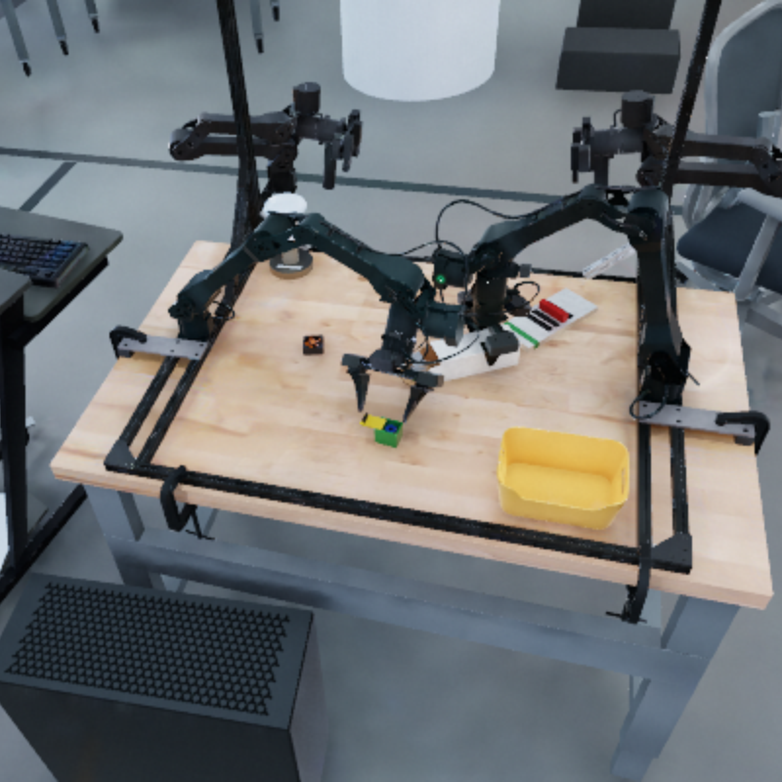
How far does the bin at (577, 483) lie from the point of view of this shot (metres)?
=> 1.38 metres.
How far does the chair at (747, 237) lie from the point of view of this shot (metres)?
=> 2.42 metres.
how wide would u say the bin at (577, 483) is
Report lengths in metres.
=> 0.21 metres.
